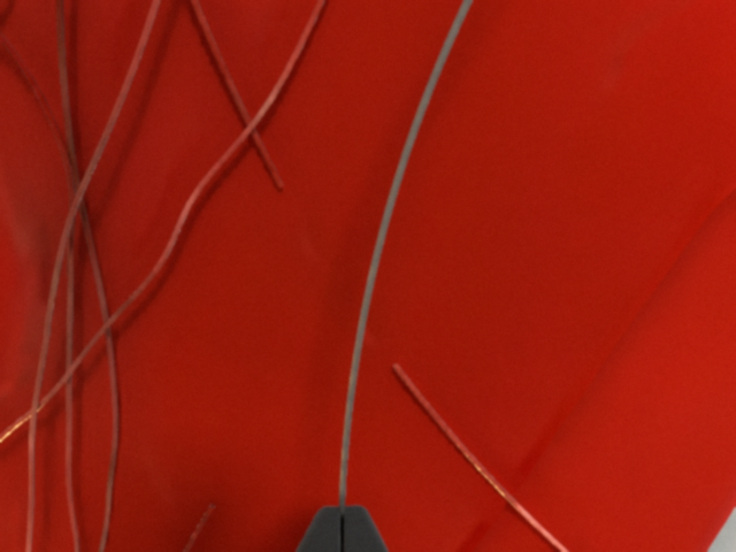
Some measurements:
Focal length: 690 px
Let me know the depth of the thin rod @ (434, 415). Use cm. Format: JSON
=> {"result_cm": 13.0}
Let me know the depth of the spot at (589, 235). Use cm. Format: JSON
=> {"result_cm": 11.5}
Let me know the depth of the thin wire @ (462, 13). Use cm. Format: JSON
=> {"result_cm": 7.4}
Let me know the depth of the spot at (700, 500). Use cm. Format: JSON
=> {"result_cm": 13.9}
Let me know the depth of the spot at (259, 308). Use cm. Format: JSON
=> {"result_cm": 12.6}
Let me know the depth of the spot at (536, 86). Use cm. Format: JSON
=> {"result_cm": 10.6}
